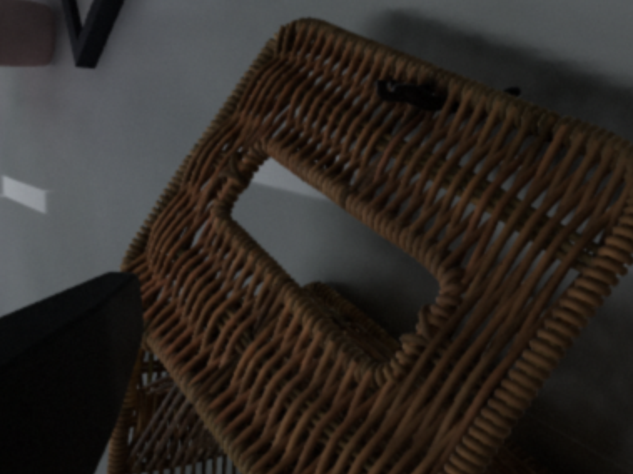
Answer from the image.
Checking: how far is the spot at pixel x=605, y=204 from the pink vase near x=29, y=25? 24.4in
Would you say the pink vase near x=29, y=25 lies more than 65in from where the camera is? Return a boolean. False
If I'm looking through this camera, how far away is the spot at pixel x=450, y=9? 11.2in
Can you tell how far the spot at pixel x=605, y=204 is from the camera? 7.2in
